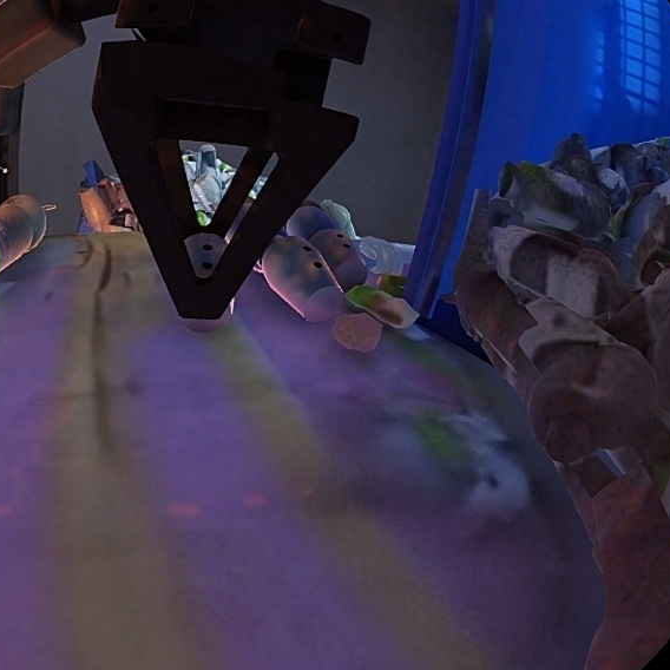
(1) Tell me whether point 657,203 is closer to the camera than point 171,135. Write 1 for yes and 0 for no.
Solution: 0
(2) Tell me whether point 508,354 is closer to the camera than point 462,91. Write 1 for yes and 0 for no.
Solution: 1
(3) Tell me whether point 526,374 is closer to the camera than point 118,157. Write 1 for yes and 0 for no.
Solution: 0
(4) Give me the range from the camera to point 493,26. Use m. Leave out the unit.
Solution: 0.111
